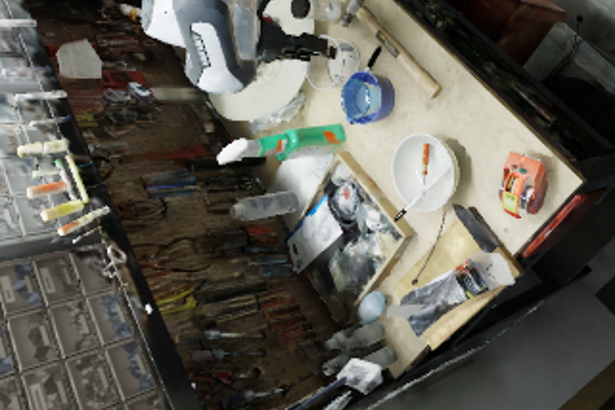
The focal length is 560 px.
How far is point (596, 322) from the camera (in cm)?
171.6
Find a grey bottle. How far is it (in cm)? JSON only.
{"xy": [246, 207], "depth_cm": 125.4}
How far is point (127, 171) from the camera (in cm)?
129.5
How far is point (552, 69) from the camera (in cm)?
142.9
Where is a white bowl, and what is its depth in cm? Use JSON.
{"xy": [407, 156], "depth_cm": 106.8}
